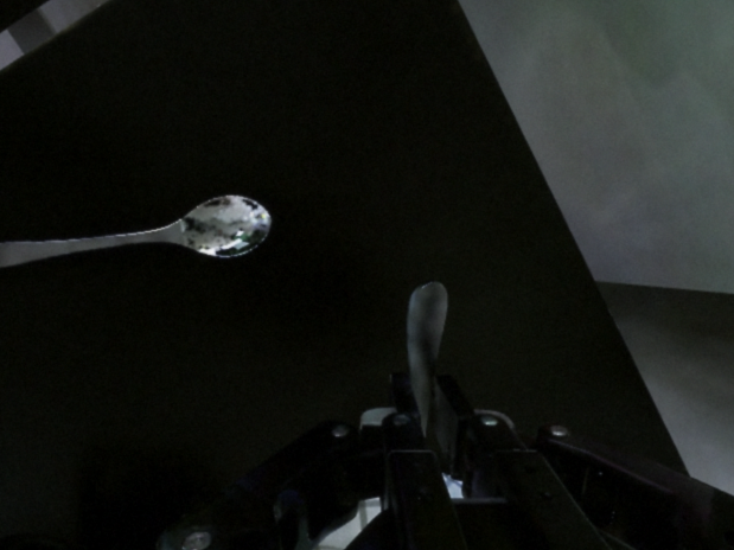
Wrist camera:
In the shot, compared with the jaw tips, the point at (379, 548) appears lower.
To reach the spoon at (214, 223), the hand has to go left.
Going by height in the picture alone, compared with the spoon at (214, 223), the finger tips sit lower.
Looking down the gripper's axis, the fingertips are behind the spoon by 4 in.
